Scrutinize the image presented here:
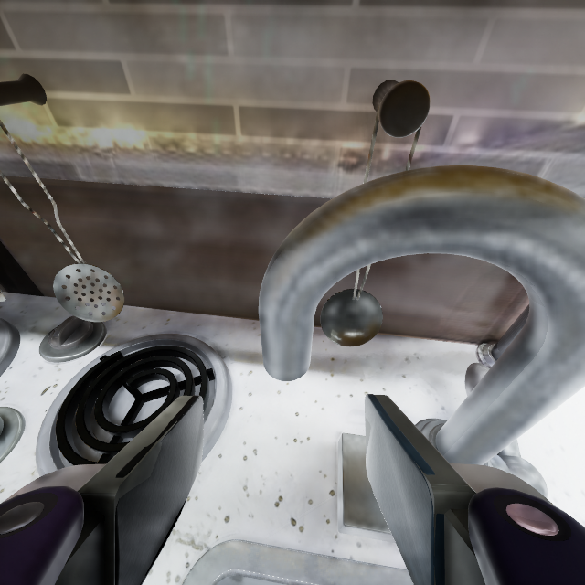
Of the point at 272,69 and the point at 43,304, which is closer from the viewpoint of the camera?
the point at 272,69

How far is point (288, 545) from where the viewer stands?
15.3 centimetres

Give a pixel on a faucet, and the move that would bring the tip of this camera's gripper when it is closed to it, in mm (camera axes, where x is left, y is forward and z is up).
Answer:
(475, 218), offset (-38, -27, 55)

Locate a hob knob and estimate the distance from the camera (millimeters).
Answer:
(64,335), 242 millimeters

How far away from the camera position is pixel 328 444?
0.636 ft

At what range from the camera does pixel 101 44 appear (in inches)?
5.10

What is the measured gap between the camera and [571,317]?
6.2 centimetres

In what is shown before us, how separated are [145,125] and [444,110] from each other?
0.522 feet

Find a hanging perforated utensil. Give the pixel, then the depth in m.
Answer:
(69, 291), 0.194 m

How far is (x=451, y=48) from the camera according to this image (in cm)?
11.5

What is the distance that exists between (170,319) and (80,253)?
102mm

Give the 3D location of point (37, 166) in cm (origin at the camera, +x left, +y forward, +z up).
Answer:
(16.8, 17.5, 8.3)

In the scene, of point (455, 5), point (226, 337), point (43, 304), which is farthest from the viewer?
point (43, 304)

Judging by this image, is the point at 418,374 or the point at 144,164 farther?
the point at 418,374

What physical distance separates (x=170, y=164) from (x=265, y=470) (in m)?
0.209

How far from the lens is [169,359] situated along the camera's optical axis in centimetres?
22.4

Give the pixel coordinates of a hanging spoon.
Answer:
[361,321]

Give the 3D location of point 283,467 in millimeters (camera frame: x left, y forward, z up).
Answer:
(6, 182, -120)

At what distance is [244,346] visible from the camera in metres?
0.258

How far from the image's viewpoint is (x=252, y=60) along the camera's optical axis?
12.6 centimetres

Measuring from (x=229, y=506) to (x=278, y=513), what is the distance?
0.100 feet
